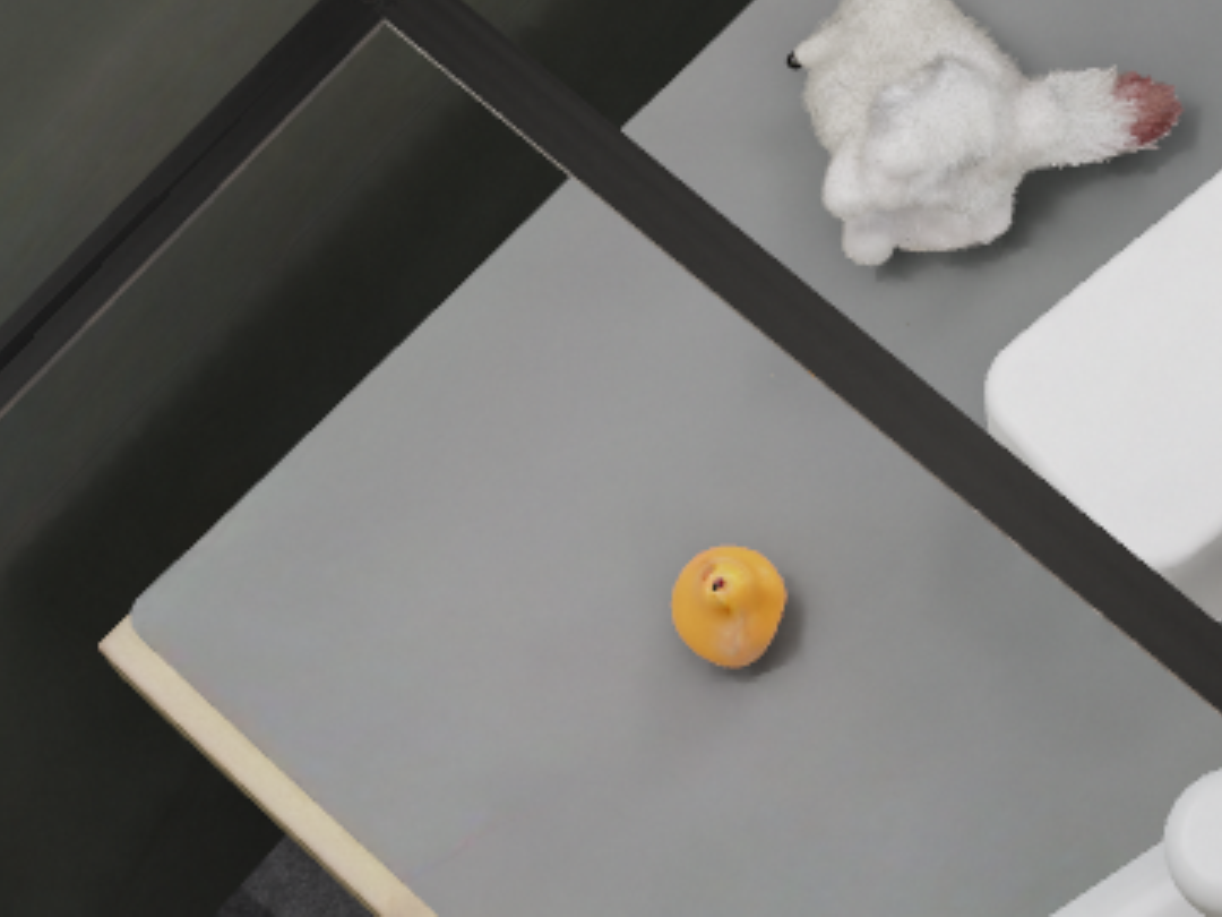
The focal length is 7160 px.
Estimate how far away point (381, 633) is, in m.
4.475
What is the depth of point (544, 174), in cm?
493.9
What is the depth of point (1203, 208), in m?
4.388
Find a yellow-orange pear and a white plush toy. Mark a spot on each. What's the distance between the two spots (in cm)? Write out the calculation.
Yellow-orange pear: pixel (724, 585), depth ≈ 435.2 cm
White plush toy: pixel (901, 79), depth ≈ 441.5 cm
Difference in the image plane ≈ 32.8 cm
Depth difference = 441.5 − 435.2 = 6.3 cm
Straight-line distance = √(difference in the image plane² + depth difference²) = √(32.8² + 6.3²) = 33.4 cm
